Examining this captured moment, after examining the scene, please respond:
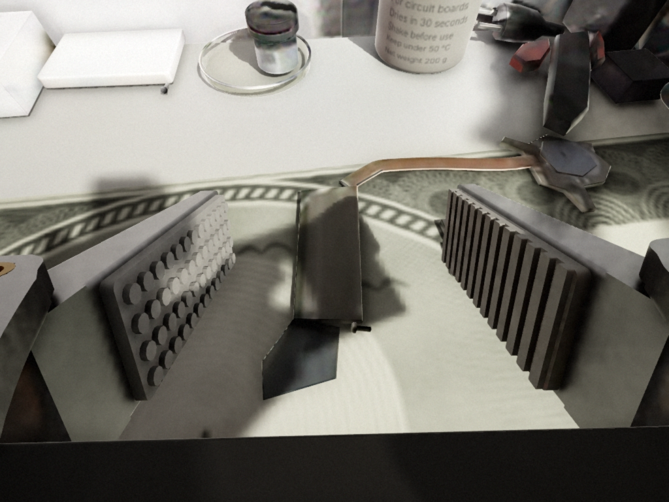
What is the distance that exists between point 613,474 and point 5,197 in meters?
0.224

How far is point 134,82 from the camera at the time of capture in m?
0.203

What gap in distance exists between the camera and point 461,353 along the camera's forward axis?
0.124 m

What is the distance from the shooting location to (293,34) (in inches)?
7.55

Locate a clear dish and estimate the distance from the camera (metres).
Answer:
(226, 51), 0.221 metres

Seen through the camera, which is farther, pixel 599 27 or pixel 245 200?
pixel 599 27

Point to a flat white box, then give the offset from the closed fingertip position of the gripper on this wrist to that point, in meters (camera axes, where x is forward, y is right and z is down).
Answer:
(88, 53), offset (0.105, -0.151, -0.112)

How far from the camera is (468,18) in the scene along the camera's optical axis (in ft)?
0.626

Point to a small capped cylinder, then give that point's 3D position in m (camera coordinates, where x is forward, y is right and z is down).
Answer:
(279,25), at (0.183, -0.029, -0.120)

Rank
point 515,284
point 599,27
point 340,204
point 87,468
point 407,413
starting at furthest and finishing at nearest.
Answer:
point 599,27
point 340,204
point 407,413
point 515,284
point 87,468

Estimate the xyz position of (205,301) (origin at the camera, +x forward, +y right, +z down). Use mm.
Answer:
(78, -29, 11)

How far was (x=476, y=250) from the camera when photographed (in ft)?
0.257

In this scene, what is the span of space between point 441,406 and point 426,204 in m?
0.086

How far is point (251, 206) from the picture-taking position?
15.8 centimetres

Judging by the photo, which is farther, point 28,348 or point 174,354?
point 174,354

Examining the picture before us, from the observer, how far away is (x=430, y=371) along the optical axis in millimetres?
120

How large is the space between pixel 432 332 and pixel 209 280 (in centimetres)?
8.3

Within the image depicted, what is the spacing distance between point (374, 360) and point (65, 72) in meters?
0.235

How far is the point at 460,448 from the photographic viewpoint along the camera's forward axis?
0.022 meters

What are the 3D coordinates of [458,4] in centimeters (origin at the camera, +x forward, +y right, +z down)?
(18.0, 6.5, -12.9)
